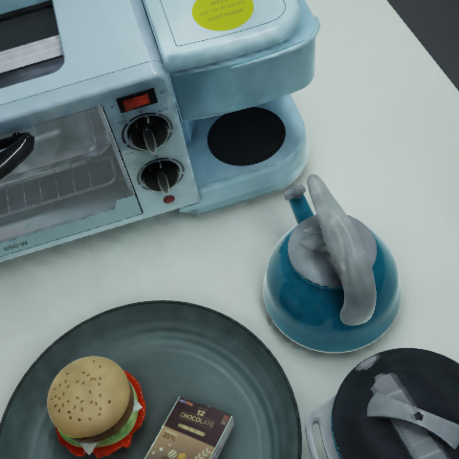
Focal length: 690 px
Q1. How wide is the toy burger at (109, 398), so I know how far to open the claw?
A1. Approx. 0.08 m.

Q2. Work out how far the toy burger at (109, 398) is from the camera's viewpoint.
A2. Approx. 0.54 m.

